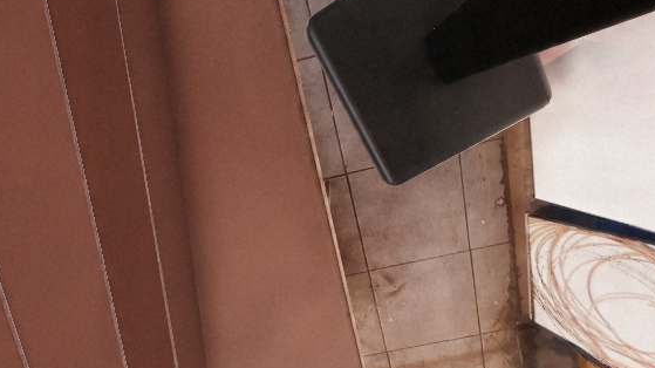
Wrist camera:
Distance from camera to point (554, 283): does it exceed 44 cm?
(A) Yes
(B) No
Answer:
(A)
Distance from camera to point (472, 123): does it exceed 200 cm?
(A) Yes
(B) No
Answer:
(B)
Distance from camera to point (152, 186): does it exceed 4.4 cm?
(A) Yes
(B) No
Answer:
(A)
Distance from camera to point (191, 349): does it exceed 3.9 cm?
(A) Yes
(B) No
Answer:
(A)
Distance from camera to point (545, 22): does it exceed 96 cm?
(A) Yes
(B) No
Answer:
(B)
Distance from camera to point (166, 130): does it exceed 20 cm?
(A) Yes
(B) No
Answer:
(B)
Say the depth of point (600, 353).
(A) 90.0 cm
(B) 61.6 cm
Answer:
(A)
what is distance between point (166, 130) and point (554, 283)
(A) 230.8 cm
(B) 140.1 cm
Answer:
(B)
